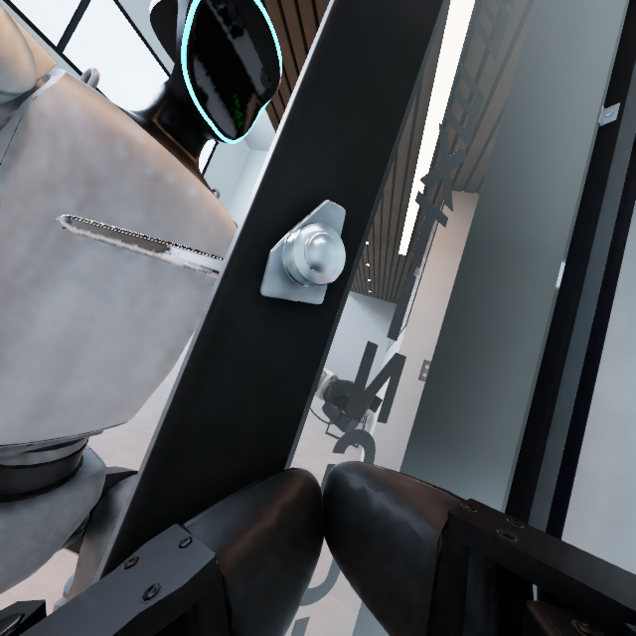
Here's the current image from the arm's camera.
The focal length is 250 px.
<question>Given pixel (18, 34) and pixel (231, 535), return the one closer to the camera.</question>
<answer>Pixel (231, 535)</answer>
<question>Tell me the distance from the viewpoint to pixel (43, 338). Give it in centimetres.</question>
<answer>18.5 centimeters</answer>
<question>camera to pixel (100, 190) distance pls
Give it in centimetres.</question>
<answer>18.3 centimeters</answer>
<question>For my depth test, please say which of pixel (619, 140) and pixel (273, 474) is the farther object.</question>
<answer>Pixel (619, 140)</answer>
